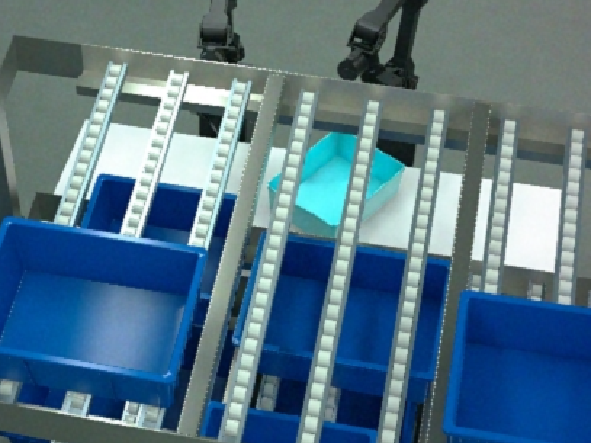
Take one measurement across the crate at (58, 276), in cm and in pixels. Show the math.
Physical size: about 30.2 cm
Opposite edges: (67, 390), (94, 231)
Size in pixels = sqrt((94 - 67)^2 + (390 - 231)^2) = 161 px
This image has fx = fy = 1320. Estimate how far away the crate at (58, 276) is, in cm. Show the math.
Depth = focal length * physical size / size in pixels = 1320 * 30.2 / 161 = 247.6 cm
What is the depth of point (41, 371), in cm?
240.5
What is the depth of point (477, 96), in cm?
480.7
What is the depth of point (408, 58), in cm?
357.9
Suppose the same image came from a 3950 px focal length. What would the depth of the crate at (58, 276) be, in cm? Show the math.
Depth = focal length * physical size / size in pixels = 3950 * 30.2 / 161 = 740.9 cm
